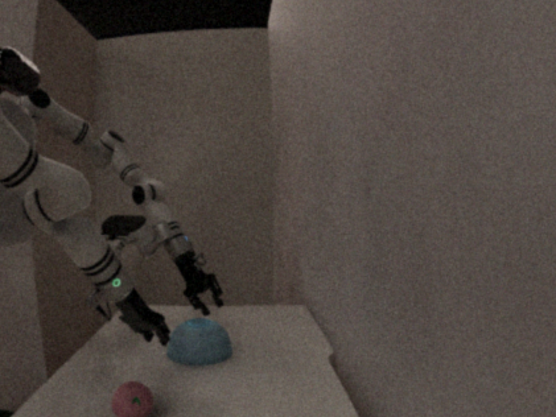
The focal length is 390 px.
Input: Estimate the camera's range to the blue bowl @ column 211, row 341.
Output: 759 millimeters
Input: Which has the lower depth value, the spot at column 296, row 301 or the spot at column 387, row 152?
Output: The spot at column 387, row 152
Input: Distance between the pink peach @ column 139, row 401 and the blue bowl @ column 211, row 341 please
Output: 273 millimeters
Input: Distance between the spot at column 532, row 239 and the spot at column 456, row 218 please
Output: 121 millimeters
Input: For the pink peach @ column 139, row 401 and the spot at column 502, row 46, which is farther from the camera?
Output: The pink peach @ column 139, row 401
